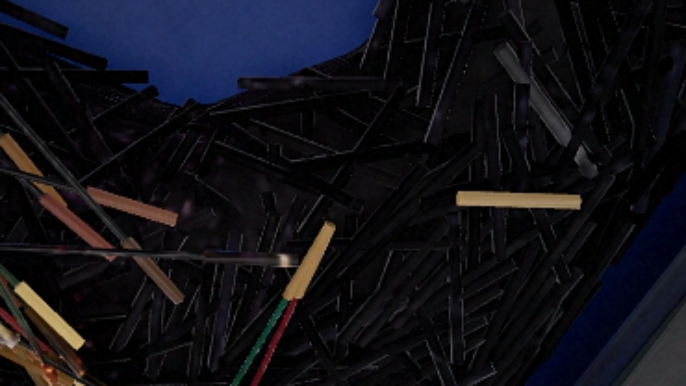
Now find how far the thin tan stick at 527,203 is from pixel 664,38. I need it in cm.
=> 3.2 cm
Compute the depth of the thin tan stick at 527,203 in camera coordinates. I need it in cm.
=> 12.9 cm
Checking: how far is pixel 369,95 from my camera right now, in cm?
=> 13.6 cm
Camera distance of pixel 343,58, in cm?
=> 14.2 cm
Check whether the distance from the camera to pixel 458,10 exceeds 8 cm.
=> yes
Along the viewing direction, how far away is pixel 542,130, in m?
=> 0.130 m
